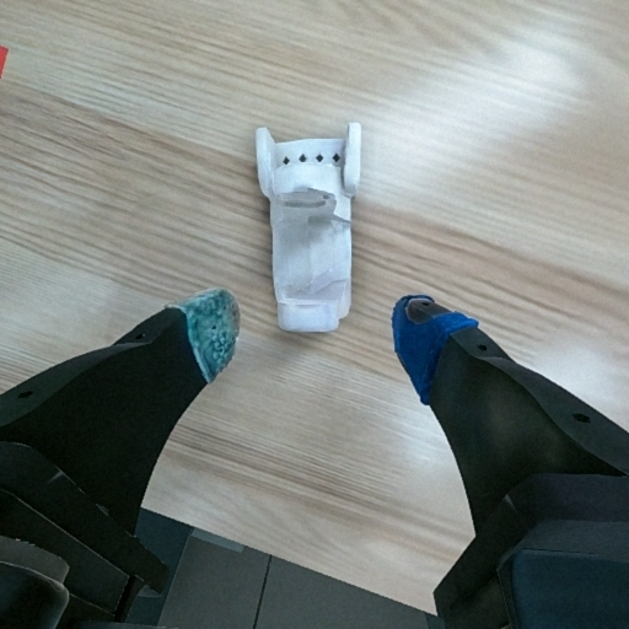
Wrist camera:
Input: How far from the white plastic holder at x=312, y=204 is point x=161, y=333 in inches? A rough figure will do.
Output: 3 inches
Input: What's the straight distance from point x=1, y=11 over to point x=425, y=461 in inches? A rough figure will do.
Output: 12 inches
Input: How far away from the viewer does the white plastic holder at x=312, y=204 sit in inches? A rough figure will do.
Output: 5 inches
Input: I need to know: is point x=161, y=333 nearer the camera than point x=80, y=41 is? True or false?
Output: true
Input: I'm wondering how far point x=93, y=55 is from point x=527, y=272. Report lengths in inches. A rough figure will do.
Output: 9 inches
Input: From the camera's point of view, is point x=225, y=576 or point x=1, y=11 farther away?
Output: point x=225, y=576
